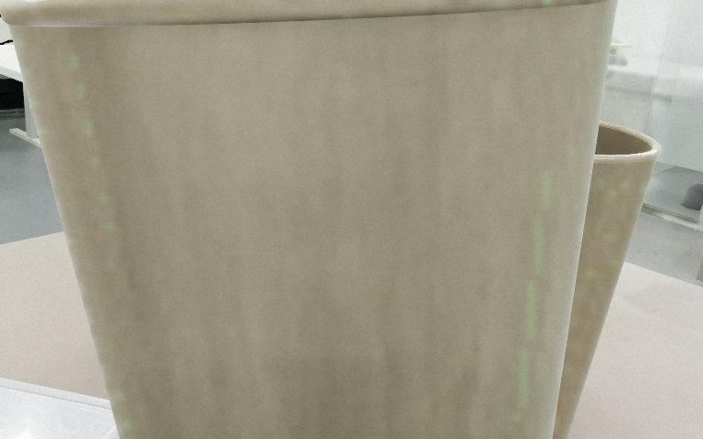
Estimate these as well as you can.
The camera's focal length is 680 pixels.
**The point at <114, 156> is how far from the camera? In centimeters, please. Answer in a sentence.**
Its depth is about 7.5 cm.

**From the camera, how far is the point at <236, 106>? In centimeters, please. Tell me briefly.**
Around 6.7 cm.

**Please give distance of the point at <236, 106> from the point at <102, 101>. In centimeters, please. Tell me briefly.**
Somewhere around 1.6 cm.

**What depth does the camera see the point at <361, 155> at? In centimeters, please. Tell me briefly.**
Looks like 6.9 cm.

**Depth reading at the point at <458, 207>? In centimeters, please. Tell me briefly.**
Maybe 7.5 cm.

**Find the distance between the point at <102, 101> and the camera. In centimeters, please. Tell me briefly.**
7.3 cm from the camera.

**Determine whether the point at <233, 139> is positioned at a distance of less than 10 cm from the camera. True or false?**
True

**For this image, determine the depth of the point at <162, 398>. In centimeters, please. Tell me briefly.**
About 8.8 cm from the camera.

